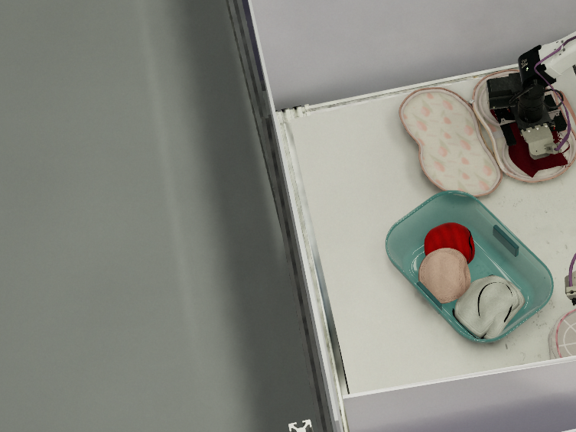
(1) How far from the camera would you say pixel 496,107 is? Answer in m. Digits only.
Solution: 2.78
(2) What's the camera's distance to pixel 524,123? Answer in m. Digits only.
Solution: 2.84
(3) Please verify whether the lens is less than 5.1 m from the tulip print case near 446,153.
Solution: yep
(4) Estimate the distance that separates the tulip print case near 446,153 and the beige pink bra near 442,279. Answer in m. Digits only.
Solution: 0.34
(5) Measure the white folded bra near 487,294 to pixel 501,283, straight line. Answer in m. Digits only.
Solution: 0.05
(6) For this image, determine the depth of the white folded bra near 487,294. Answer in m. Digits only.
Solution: 2.72
